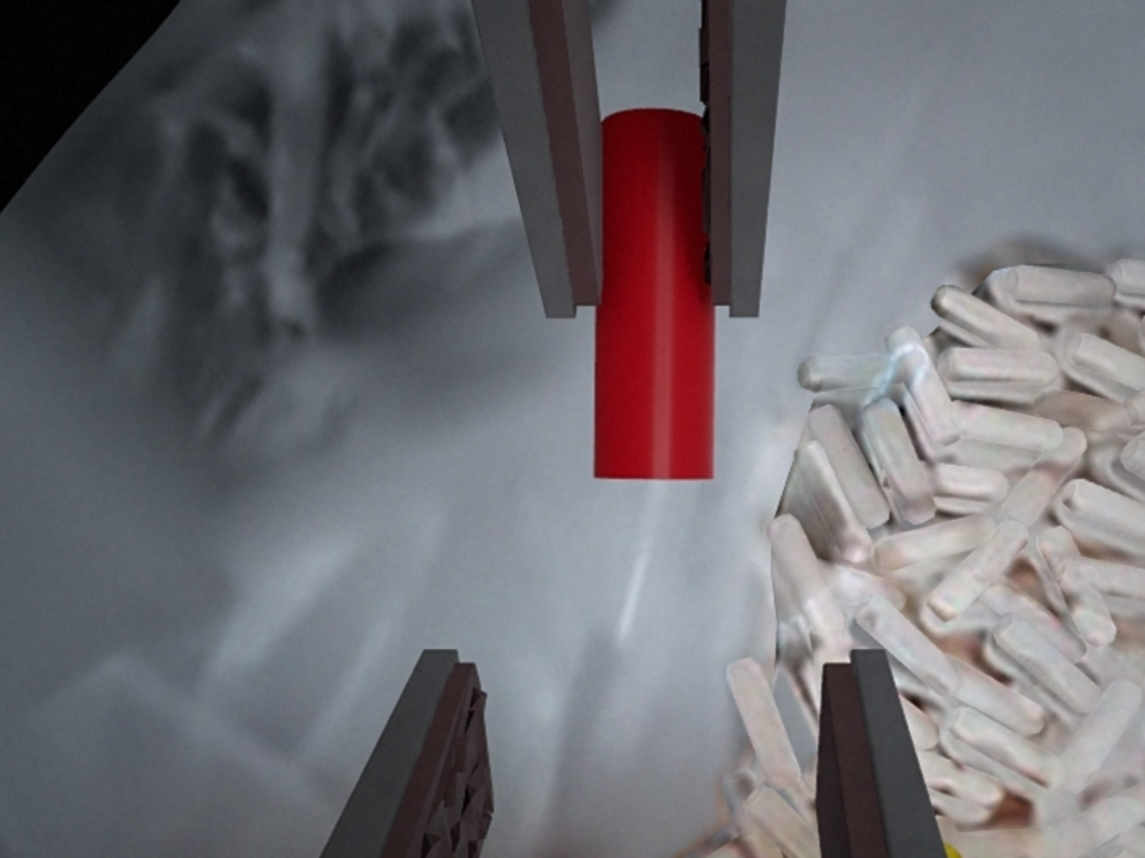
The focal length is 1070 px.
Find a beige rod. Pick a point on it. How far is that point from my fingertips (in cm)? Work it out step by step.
Where the fingertips would meet: pixel (656, 732), depth ≈ 11.4 cm
Beige rod: pixel (901, 468), depth ≈ 26.6 cm
Forward = object depth − fingertip depth = 26.6 − 11.4 = 15.2 cm
Right of the fingertips ≈ 5.1 cm
Down from the fingertips ≈ -3.5 cm
Distance = √(forward² + right² + down²) = √(15.2² + 5.1² + (-3.5)²) = 16.4 cm
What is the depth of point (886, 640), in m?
0.265
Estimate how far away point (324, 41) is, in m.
0.224
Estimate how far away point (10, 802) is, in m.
0.218
